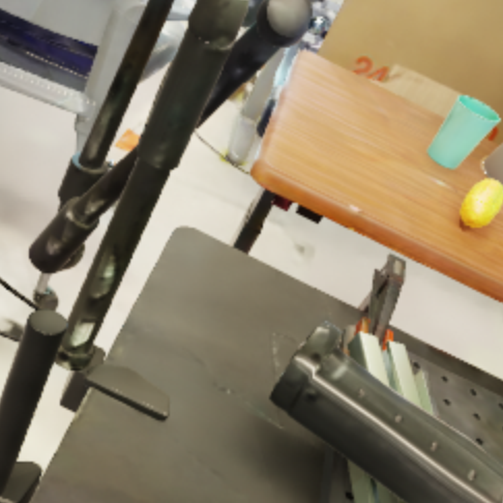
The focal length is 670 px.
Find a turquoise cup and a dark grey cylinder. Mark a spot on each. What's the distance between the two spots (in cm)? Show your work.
Turquoise cup: at (448, 154), depth ≈ 72.2 cm
Dark grey cylinder: at (446, 462), depth ≈ 33.9 cm
Difference in the image plane ≈ 28.8 cm
Depth difference = 72.2 - 33.9 = 38.3 cm
Distance = √(difference in the image plane² + depth difference²) = √(28.8² + 38.3²) = 47.9 cm
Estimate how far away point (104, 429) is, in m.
0.390
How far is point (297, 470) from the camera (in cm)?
42.0
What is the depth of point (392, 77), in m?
0.867
